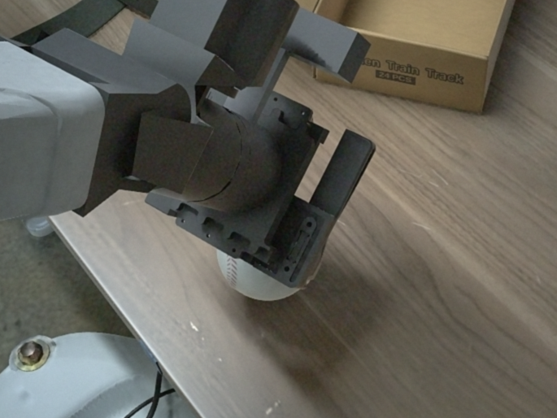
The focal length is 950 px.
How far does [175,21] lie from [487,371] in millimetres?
326

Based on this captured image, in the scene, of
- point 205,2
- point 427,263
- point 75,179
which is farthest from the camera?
point 427,263

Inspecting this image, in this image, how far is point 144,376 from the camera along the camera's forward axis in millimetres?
1205

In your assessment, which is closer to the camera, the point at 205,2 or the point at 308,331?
the point at 205,2

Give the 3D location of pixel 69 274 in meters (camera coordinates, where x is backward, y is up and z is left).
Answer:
(-1.728, -0.119, 0.380)

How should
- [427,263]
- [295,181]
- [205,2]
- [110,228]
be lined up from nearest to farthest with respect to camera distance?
1. [205,2]
2. [295,181]
3. [427,263]
4. [110,228]

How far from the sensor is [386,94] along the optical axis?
2.549 feet

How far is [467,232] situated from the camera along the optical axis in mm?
696

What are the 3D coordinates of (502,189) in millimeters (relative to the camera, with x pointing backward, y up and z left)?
(-714, 15, -168)

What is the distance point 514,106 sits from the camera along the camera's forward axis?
0.757 meters

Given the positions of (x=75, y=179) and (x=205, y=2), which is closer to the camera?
(x=75, y=179)

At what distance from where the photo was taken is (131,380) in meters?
1.204

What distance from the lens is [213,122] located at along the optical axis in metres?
0.481

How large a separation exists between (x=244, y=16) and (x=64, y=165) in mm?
137

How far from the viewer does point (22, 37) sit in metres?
0.827

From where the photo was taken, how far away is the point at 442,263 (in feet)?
2.242

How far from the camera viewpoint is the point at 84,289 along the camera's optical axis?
1706mm

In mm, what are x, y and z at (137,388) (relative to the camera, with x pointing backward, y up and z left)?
(-1204, -227, 178)

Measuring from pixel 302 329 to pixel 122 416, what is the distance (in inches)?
23.98

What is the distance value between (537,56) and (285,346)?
328mm

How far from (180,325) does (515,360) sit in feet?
0.760

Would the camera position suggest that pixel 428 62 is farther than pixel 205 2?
Yes

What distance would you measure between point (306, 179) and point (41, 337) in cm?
64.4
